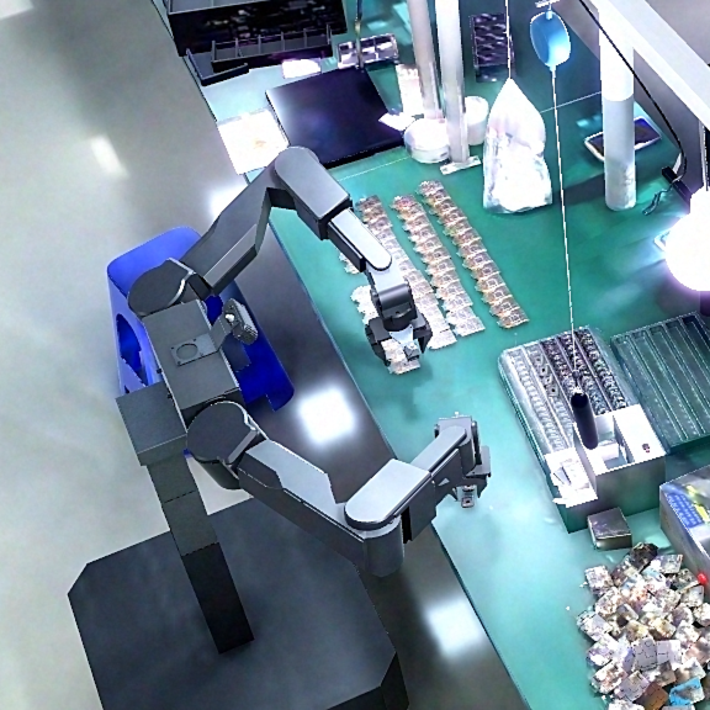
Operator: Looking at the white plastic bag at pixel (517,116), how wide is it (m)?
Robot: Around 0.13 meters
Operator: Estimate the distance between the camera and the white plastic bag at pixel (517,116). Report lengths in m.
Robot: Around 3.23 meters
